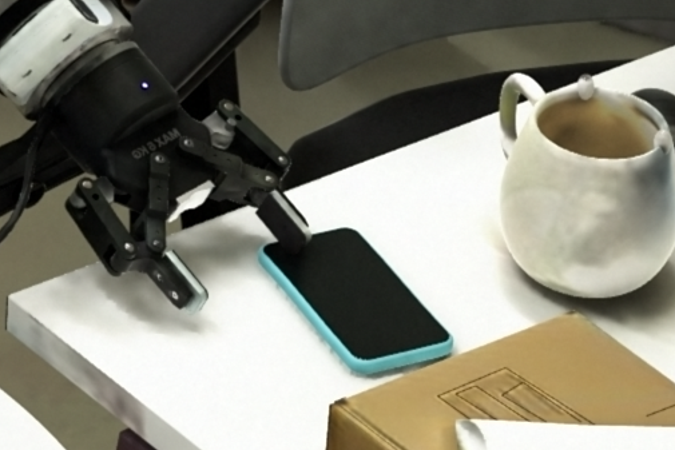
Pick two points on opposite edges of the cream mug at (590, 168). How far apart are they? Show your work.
Physical span ≈ 13.9 cm
Opposite edges: (590, 76), (590, 297)
Apparent span = 297 − 76 = 221 px
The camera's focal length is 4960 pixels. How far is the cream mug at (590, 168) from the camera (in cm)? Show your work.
Depth = focal length × physical span / apparent span = 4960 × 13.9 / 221 = 312.0 cm
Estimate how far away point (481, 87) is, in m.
3.719
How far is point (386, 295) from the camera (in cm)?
301.3
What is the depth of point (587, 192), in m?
2.993
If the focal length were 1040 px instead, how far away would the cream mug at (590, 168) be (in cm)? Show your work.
Depth = focal length × physical span / apparent span = 1040 × 13.9 / 221 = 65.4 cm
